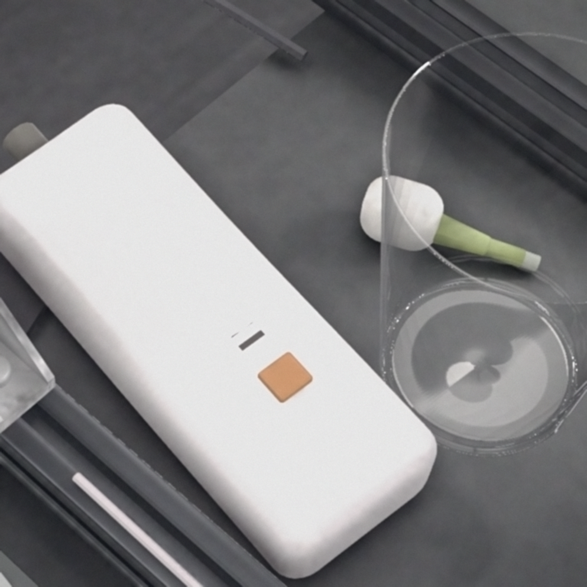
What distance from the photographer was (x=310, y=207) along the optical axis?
47.5 centimetres

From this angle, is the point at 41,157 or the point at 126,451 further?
the point at 41,157

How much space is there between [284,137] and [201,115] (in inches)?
1.02

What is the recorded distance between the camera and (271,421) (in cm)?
40.6

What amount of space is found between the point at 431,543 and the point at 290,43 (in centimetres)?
16.2

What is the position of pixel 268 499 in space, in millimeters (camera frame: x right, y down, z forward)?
(-6, 50, 396)

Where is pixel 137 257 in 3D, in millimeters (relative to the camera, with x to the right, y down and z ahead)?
(-40, -9, 425)

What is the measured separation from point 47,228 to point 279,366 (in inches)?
2.82

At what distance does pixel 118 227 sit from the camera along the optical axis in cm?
42.9

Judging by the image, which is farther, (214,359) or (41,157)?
(41,157)

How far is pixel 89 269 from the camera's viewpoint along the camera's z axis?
1.386 ft

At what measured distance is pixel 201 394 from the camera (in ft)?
1.336

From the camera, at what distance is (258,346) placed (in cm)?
41.6

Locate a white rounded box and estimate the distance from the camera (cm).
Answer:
(152,268), 42.4 cm

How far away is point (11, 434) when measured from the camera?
0.409 metres

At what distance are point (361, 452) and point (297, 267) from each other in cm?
7.7

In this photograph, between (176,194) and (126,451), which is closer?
(126,451)

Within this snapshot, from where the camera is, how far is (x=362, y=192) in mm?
479
